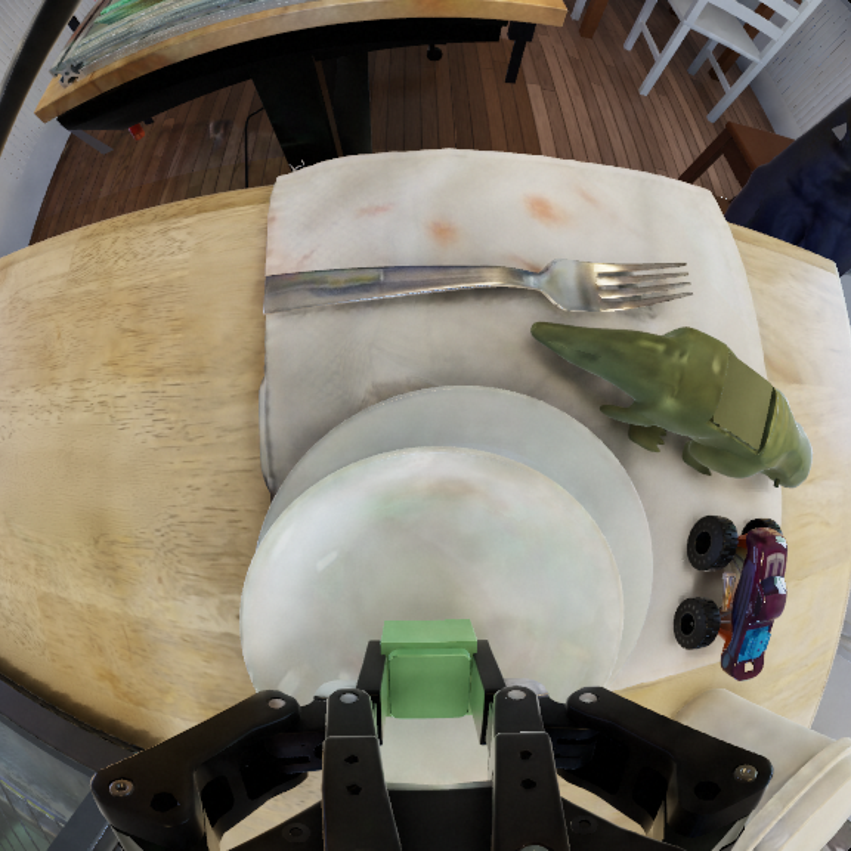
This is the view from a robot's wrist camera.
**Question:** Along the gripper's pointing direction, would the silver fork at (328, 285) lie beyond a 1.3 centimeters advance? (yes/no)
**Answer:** yes

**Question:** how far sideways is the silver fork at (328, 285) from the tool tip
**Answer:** 0.043 meters left

